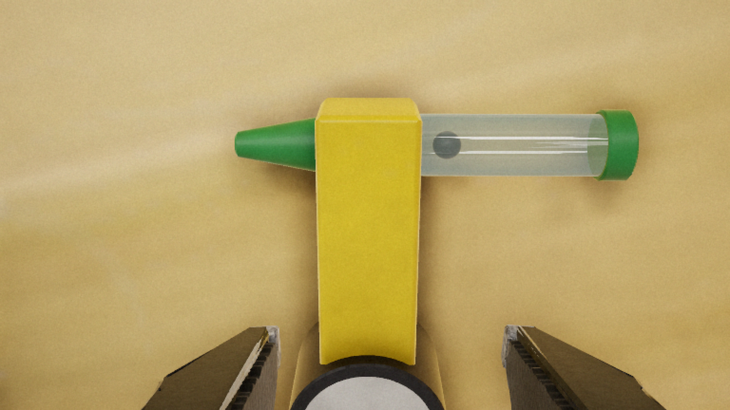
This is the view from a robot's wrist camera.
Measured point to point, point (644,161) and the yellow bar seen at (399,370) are 2.0 inches apart.
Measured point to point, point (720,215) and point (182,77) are 3.4 inches apart.
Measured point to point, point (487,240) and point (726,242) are 1.5 inches apart.
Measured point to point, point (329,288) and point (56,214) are 1.9 inches apart.
